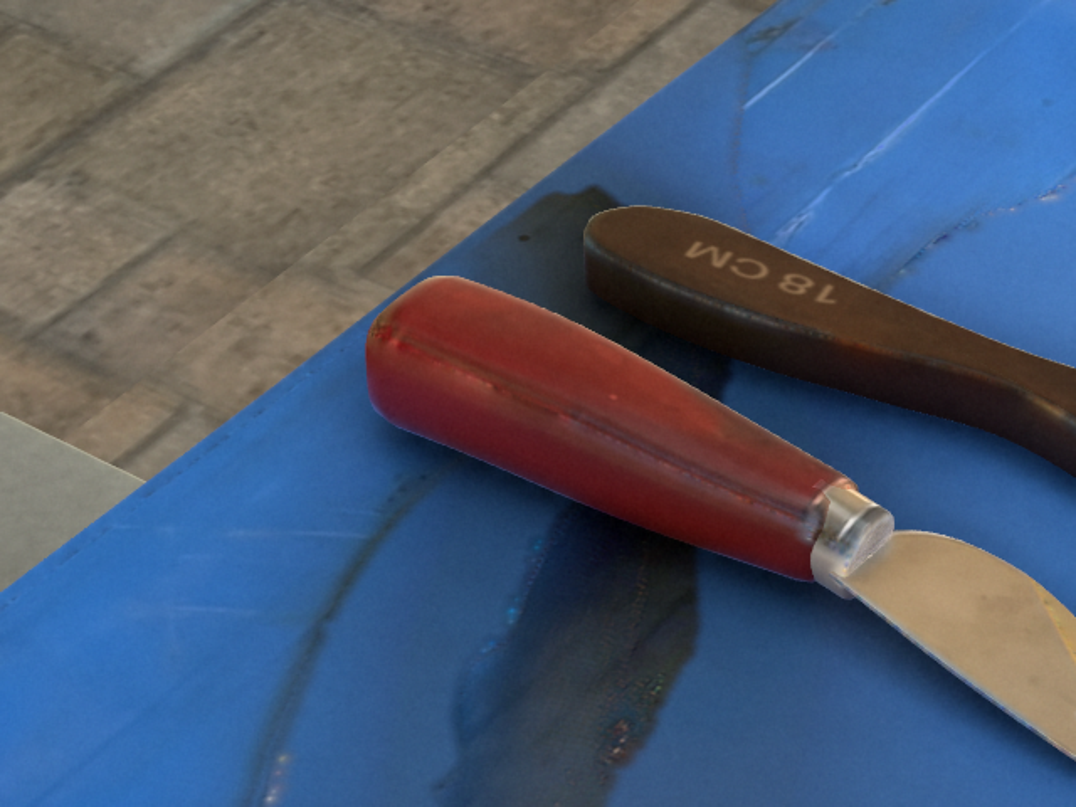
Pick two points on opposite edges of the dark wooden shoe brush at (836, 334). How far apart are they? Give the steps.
True size ≈ 2.3 cm
Edges: (817, 384), (858, 282)
Size in pixels = sqrt((858 - 817)^2 + (384 - 282)^2) = 110 px
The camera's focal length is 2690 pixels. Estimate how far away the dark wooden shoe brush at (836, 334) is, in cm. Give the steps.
Distance = focal length * true size / size in pixels = 2690 * 2.3 / 110 = 56.2 cm
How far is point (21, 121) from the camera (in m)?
1.675
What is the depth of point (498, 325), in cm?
52.4
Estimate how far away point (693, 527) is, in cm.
50.1
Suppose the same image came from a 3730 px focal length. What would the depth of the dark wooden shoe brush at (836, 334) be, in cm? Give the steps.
Distance = focal length * true size / size in pixels = 3730 * 2.3 / 110 = 78.0 cm
